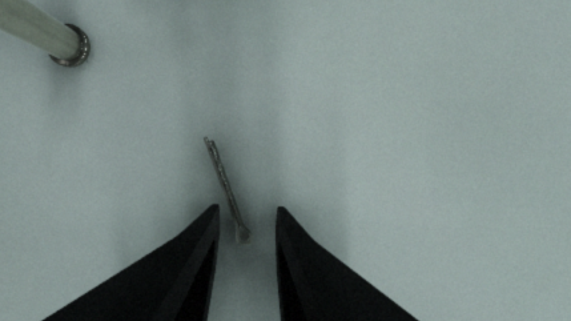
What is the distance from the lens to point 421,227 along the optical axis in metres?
0.13

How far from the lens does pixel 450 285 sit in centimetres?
13.6

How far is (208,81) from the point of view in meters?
0.12

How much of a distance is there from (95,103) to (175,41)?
1.78 inches

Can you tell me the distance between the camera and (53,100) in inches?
4.20

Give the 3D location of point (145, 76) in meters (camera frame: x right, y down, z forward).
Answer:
(-0.064, -0.038, 0.112)

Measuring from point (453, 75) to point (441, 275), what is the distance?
0.09 metres

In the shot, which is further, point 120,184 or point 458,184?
point 458,184

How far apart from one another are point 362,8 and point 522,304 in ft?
0.51

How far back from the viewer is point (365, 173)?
128mm

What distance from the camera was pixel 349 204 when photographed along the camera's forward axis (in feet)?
0.42

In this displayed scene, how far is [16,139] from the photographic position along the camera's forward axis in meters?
0.10

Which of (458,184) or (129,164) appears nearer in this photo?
(129,164)

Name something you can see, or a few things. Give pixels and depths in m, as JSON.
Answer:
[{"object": "silver cotter pin", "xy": [224, 177], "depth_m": 0.115}]

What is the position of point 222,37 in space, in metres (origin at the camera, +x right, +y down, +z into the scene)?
(-0.029, -0.055, 0.116)

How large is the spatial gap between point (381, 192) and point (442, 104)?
48 millimetres

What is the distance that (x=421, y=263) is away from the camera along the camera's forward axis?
134 millimetres

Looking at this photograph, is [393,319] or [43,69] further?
[43,69]
